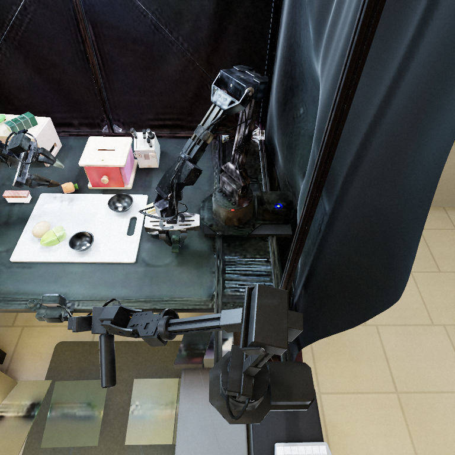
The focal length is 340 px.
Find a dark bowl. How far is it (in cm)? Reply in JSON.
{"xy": [122, 203], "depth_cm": 113.4}
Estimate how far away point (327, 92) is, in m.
0.58
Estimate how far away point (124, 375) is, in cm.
151.7
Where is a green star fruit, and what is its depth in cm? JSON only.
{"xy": [51, 239], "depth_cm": 99.7}
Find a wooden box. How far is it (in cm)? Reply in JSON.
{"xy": [117, 154], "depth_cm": 113.7}
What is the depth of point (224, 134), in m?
1.38
